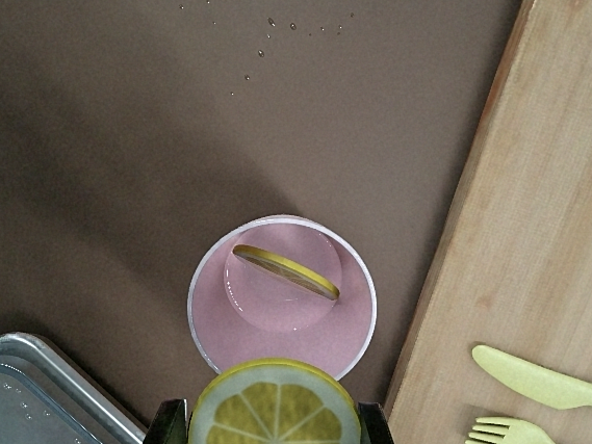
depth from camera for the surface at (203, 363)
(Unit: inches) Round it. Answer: About 10in.
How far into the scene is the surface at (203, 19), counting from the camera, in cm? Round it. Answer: About 22cm.
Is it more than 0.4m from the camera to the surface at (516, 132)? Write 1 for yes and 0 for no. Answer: 0
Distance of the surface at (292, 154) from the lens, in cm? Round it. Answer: About 24cm.
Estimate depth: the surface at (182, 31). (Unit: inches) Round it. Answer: About 9in.
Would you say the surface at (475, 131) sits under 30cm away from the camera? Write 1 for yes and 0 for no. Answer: 1
